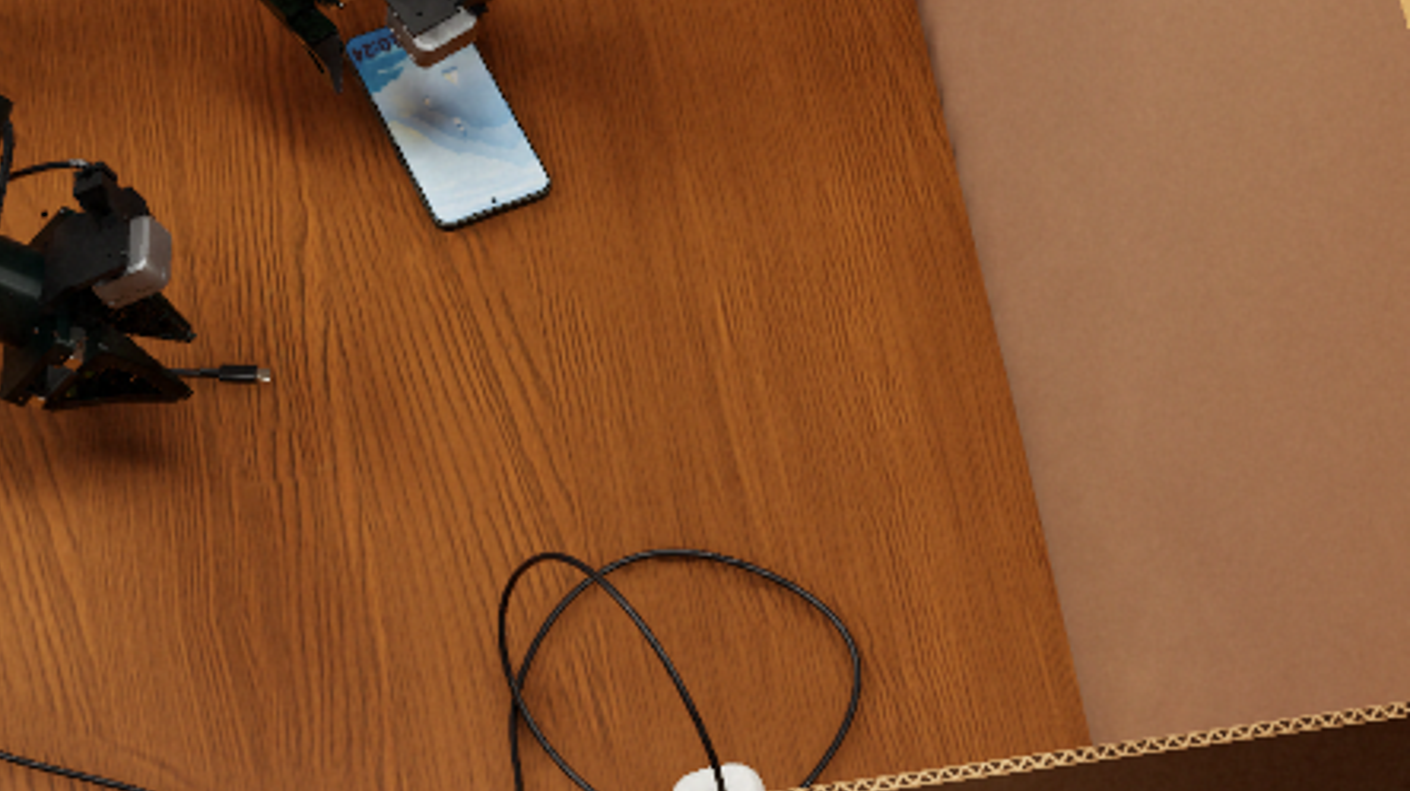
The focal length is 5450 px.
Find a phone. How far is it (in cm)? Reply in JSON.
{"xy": [481, 135], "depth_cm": 326.3}
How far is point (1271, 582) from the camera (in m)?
2.459
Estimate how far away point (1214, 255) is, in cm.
250.0
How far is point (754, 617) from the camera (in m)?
3.071
